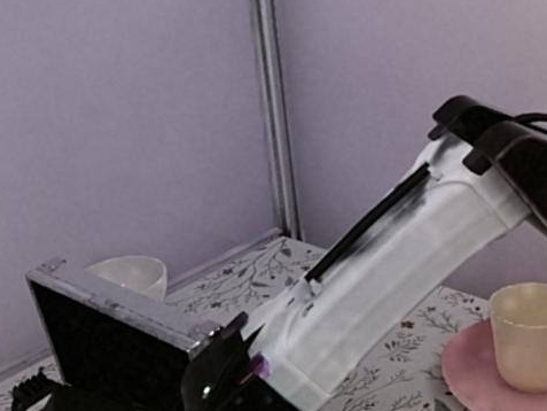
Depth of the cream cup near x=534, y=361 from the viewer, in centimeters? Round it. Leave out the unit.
83

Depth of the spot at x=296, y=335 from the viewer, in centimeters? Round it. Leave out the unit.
49

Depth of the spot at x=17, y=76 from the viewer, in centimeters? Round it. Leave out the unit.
102

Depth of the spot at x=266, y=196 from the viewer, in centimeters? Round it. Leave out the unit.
135

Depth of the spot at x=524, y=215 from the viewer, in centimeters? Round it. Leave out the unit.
49

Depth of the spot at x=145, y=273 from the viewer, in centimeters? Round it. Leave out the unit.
113

